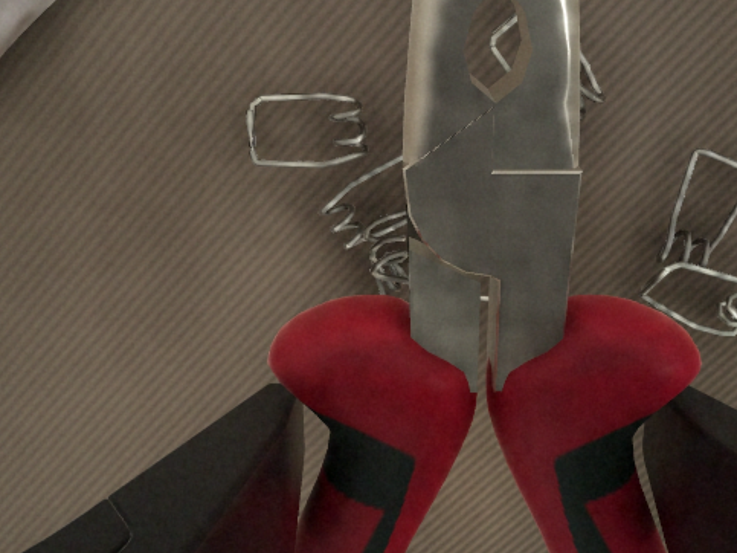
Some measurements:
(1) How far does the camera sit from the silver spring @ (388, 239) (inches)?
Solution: around 5.8 in
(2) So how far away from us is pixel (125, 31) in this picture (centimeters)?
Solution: around 14.8 cm
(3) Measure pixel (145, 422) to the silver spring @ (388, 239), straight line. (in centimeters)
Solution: around 6.5 cm
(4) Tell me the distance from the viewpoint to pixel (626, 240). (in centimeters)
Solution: around 15.8 cm
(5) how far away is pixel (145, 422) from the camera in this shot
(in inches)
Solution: around 6.9 in
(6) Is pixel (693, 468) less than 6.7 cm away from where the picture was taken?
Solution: no
